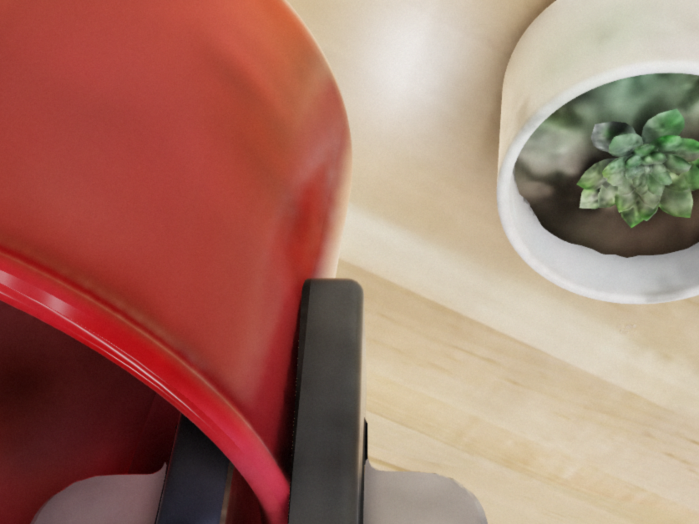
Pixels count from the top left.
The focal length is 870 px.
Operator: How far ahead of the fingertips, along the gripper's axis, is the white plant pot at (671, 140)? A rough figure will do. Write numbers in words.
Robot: Five inches.
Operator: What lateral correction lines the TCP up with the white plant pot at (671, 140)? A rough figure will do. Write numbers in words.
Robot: Right by three inches.
